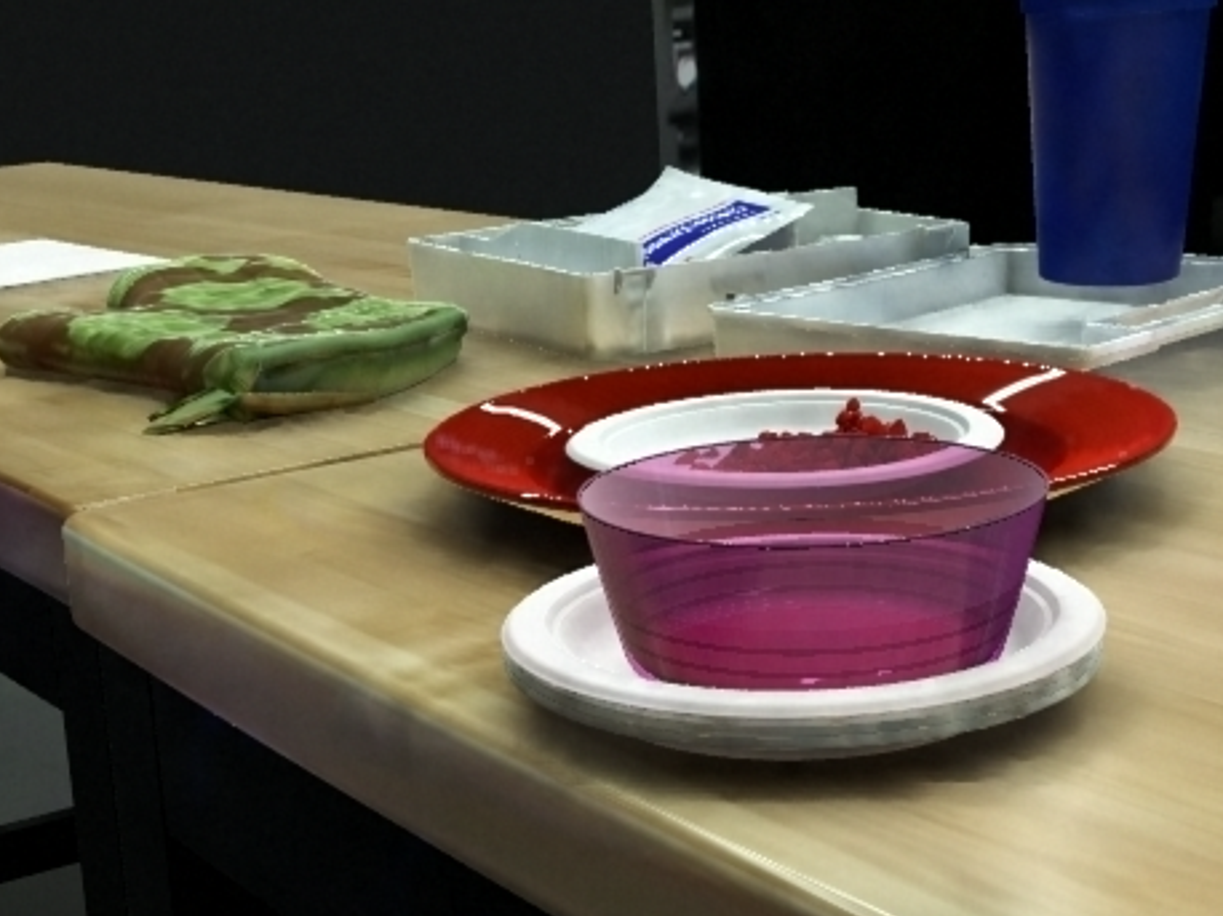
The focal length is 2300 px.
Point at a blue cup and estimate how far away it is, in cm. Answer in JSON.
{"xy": [1101, 6], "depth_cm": 100.4}
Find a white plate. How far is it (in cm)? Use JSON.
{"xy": [1050, 647], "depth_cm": 55.3}
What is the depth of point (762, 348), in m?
1.02
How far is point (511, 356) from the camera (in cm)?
111.6
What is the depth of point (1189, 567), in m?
0.69
